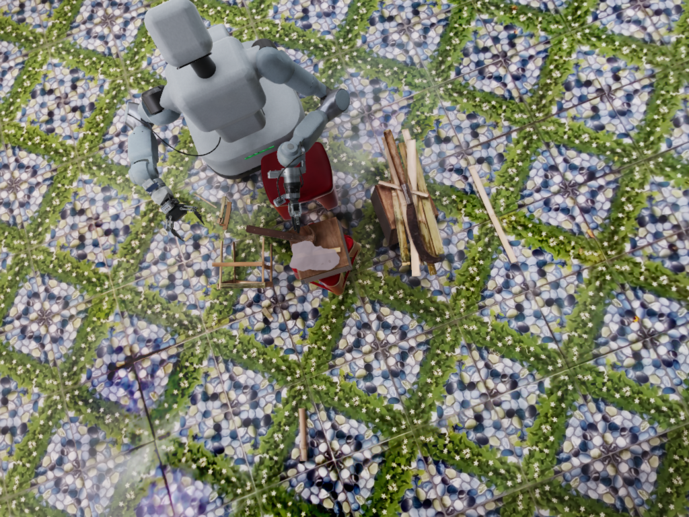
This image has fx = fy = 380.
- Compute the norm of the vector from the mottled bamboo strip at pixel (405, 262) to the wide olive bamboo strip at pixel (439, 246). Report lengths in m. Leave out the unit.
= 0.17
- How far back from the lens is the wide olive bamboo strip at pixel (439, 246)? Report lengths in m. Leave out the unit.
= 1.69
- Looking at this photo, what's the depth of point (536, 499)? Report lengths in m. Leave out the unit.
= 1.74
- Identify whichever of the flat grey sheet at pixel (305, 257) and point (249, 450) lies farther from the camera.
= point (249, 450)
